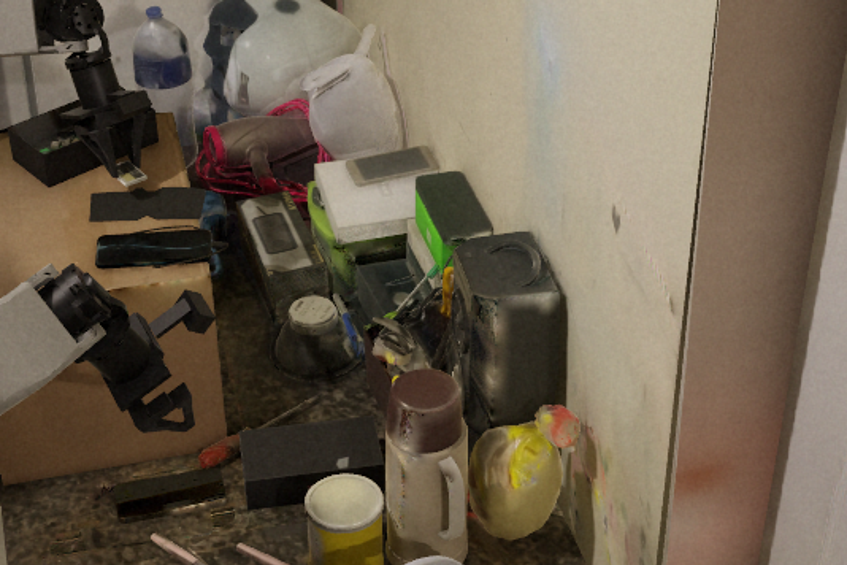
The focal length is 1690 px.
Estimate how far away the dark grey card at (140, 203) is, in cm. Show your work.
Physical span ≈ 15.4 cm
Edges: (90, 205), (204, 202)
Span in the image = √((204 − 90)² + (205 − 202)²) = 114 px
Distance = focal length × physical span ÷ span in the image = 1690 × 15.4 ÷ 114 = 228.3 cm
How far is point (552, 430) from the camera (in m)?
2.123
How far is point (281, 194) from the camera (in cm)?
273.4
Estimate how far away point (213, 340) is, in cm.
226.6
